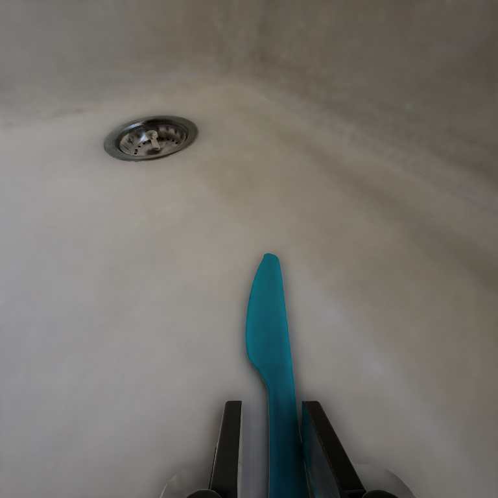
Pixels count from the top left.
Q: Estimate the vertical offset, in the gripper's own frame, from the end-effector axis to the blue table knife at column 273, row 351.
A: Up: 22mm.
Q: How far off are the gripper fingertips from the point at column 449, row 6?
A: 311mm.
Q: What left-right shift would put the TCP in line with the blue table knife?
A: Right: 3mm.
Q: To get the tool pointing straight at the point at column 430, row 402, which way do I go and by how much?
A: Right: 74mm and up: 3mm.
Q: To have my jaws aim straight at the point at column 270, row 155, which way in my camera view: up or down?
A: Up.
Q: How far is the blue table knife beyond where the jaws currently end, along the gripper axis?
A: 18mm.
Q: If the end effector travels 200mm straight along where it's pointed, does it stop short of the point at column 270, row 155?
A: Nope.
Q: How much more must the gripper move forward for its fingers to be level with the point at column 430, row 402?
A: 10mm.
